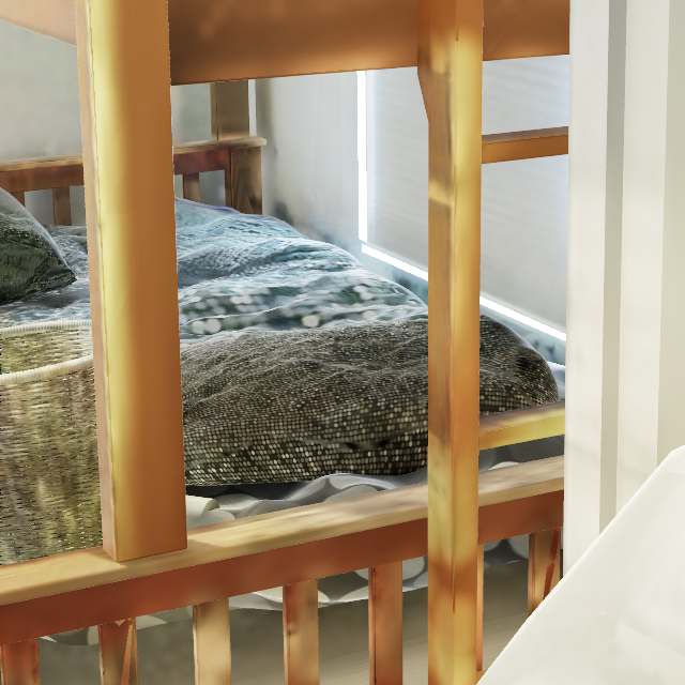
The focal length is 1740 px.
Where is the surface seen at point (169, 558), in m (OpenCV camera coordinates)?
(-0.168, 0.209, 1.692)

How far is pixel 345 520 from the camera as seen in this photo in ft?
5.826

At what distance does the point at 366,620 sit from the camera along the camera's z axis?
6.853ft

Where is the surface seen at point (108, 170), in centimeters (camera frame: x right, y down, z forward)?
(-21.1, -15.5, 157.5)

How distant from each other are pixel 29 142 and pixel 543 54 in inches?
88.92

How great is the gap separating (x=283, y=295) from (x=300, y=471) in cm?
98.9

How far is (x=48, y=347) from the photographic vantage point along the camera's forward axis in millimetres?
2088

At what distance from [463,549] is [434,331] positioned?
0.743ft

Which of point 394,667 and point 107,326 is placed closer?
point 107,326

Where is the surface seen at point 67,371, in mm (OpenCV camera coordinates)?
(-289, 31, 1839)

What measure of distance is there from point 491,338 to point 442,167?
73.2cm

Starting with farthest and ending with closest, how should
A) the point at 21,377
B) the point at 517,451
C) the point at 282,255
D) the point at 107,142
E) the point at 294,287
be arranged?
1. the point at 282,255
2. the point at 294,287
3. the point at 517,451
4. the point at 21,377
5. the point at 107,142

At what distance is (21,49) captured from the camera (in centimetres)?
377.4

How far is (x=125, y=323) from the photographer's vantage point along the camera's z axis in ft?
5.317

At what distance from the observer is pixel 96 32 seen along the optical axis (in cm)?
153.8

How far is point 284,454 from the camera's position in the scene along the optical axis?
2.194 m

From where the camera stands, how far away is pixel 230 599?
6.098ft

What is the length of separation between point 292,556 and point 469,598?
187 mm

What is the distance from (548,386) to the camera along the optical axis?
2.319 metres

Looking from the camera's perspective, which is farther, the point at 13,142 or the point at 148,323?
the point at 13,142

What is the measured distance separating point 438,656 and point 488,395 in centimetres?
50.9

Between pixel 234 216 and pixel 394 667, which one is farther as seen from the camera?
pixel 234 216

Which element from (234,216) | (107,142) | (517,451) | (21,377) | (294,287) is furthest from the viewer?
(234,216)
